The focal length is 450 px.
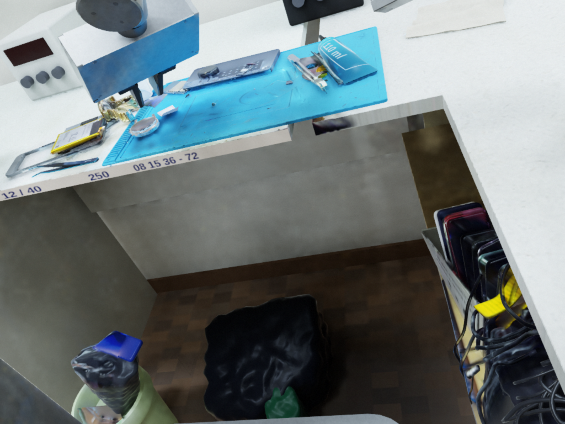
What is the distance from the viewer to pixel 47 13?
1.036m

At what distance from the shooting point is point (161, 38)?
0.530 metres

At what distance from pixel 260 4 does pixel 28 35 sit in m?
0.494

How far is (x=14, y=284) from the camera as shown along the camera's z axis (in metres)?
1.151

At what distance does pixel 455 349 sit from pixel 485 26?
0.464m

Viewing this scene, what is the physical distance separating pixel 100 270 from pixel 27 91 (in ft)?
2.184

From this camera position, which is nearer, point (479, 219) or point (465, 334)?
point (479, 219)

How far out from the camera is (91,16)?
36.6 cm

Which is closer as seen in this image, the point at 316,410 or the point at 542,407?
the point at 542,407

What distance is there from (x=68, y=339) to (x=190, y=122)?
0.939 m

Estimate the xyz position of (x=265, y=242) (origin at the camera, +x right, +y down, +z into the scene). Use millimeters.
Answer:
(-60, 103, 1551)

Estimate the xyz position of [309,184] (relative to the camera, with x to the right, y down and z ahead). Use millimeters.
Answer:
(81, -83, 1372)

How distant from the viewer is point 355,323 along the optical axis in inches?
54.80

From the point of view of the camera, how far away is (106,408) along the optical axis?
3.691 feet

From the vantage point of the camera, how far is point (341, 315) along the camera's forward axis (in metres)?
1.431

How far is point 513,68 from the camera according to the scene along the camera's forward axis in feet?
1.654

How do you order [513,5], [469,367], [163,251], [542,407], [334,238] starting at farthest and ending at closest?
1. [163,251]
2. [334,238]
3. [469,367]
4. [513,5]
5. [542,407]
